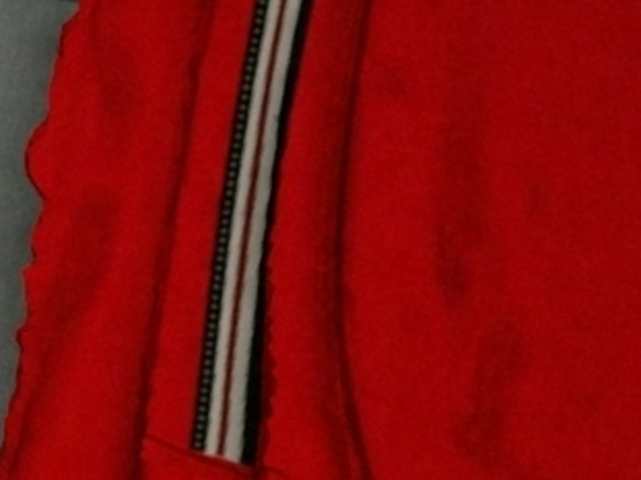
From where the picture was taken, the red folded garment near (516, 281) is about 1.65 meters away.
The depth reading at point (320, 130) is 1.66 meters.
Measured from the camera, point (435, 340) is 1.64 meters away.
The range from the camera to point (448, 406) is 1.63 meters.
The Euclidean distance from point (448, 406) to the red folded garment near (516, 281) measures 0.04 meters.
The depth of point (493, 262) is 1.65 meters.
